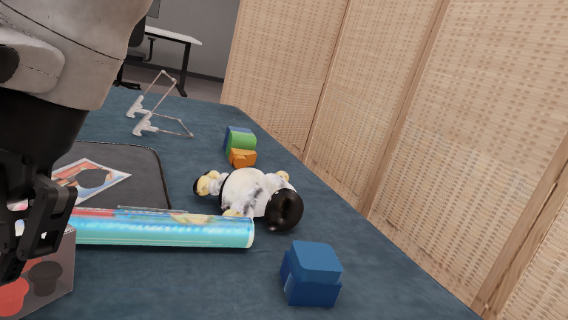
(1) More than 2 m between the camera and the wire stand at (141, 126)? Return a boolean.
Solution: false
(2) Depth of the plastic food wrap roll at (234, 232) minus depth of pixel (30, 154)?
Solution: 0.225 m
(3) Out of the blue block at (319, 267) and the green toy block at (246, 139), which one is the farther away?
Solution: the green toy block
(4) What is the Euclidean distance between the blue block at (319, 267) and pixel (113, 158)?
Solution: 0.464 m
(5) What depth would a depth sensor at the camera report for pixel (313, 301)?
Solution: 0.422 m
(6) Can you see whether pixel (113, 158) or the orange toy block at (237, 159) is farther from the camera?
Solution: the orange toy block at (237, 159)
